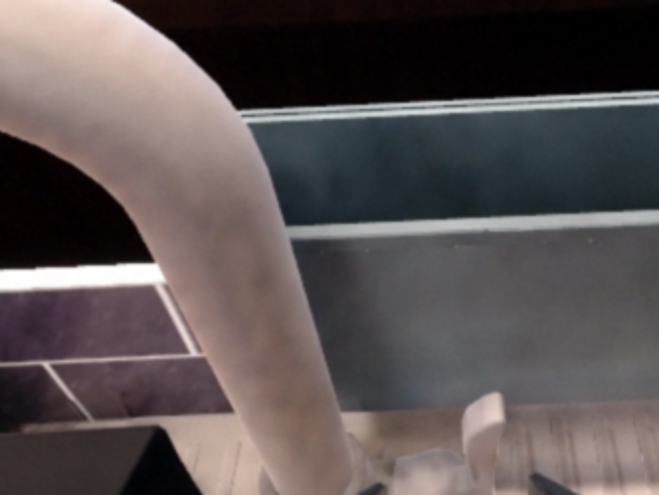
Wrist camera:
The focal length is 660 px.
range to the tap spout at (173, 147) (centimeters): 10.9
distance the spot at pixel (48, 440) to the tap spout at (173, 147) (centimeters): 6.3
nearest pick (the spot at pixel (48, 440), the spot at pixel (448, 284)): spot at pixel (48, 440)
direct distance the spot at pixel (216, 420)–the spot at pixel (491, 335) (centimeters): 16.6
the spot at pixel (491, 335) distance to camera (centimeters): 20.3
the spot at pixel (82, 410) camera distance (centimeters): 33.0
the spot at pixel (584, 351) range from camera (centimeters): 20.9
